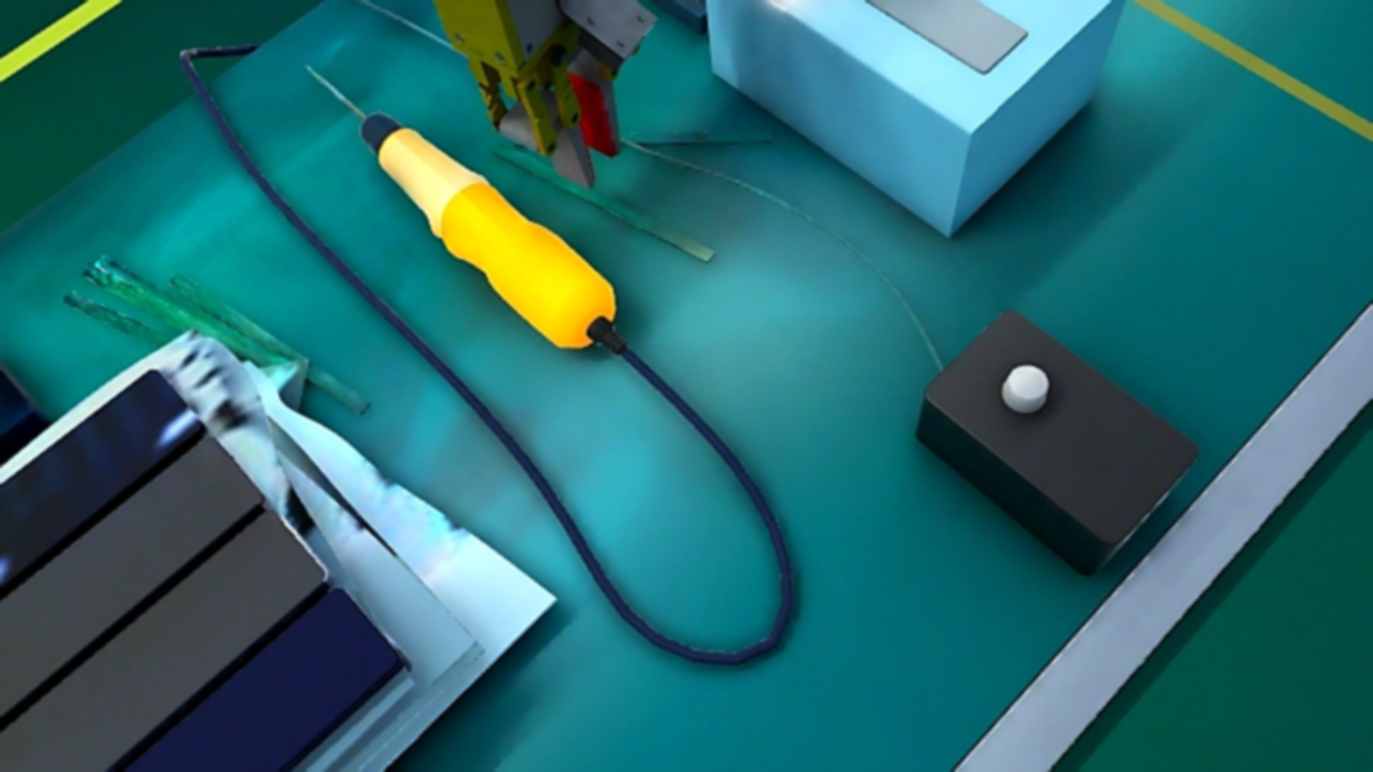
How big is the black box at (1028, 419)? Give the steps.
Actual span ≈ 11.0 cm
Edge pixels: (954, 358), (1147, 516)
Span in pixels = sqrt((1147 - 954)^2 + (516 - 358)^2) = 249 px
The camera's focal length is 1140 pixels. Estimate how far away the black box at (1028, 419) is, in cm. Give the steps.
Distance from the camera = focal length * actual span / span in pixels = 1140 * 11.0 / 249 = 50.4 cm
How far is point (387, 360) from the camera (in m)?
0.624
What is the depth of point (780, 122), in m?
0.674
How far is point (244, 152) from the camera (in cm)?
69.1
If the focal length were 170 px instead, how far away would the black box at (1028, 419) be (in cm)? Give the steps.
Distance from the camera = focal length * actual span / span in pixels = 170 * 11.0 / 249 = 7.5 cm
